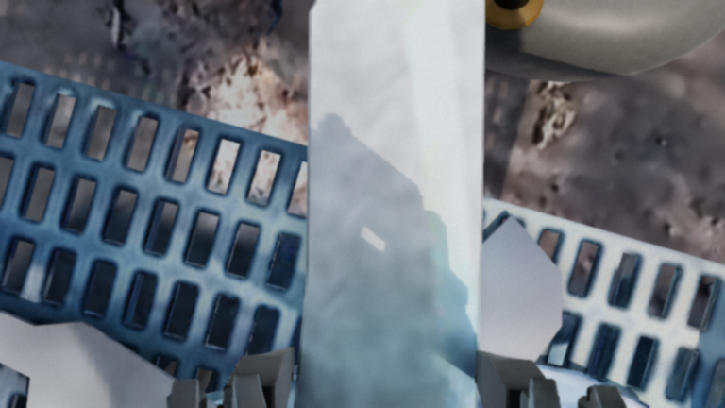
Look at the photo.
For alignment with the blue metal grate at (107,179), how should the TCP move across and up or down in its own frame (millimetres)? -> 125 millimetres left / 57 millimetres up.
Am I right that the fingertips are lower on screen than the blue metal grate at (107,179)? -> Yes.
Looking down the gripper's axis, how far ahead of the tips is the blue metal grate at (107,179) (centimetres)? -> About 8.9 centimetres.
